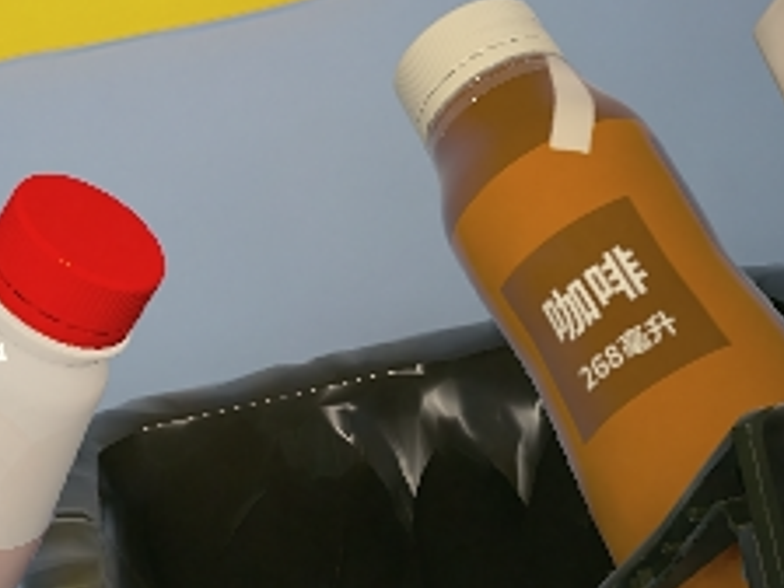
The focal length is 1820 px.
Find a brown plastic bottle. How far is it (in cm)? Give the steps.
Location: (617, 236)
Opposite edges: (511, 346), (700, 206)
Apparent size = √((700 - 511)² + (346 - 206)²) = 235 px
Real size ≈ 4.6 cm
Distance = focal length · real size / apparent size = 1820 · 4.6 / 235 = 35.6 cm
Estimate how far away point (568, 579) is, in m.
0.684
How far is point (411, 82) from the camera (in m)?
0.392
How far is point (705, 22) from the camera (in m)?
0.748
